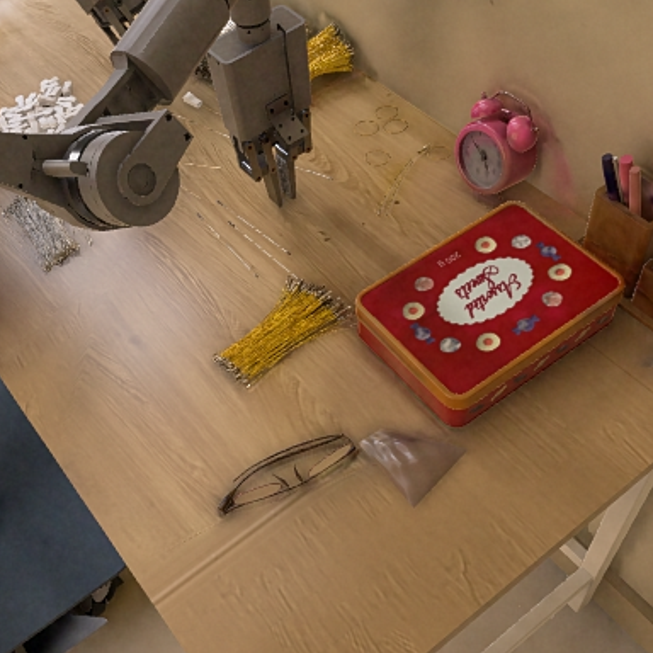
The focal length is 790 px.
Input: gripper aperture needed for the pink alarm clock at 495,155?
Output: The pink alarm clock at 495,155 is roughly 3.5 in across.
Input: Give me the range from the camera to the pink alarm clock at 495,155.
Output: Measured from the camera, the pink alarm clock at 495,155 is 34.0 in away.
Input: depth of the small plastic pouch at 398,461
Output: The small plastic pouch at 398,461 has a depth from the camera of 28.9 in.
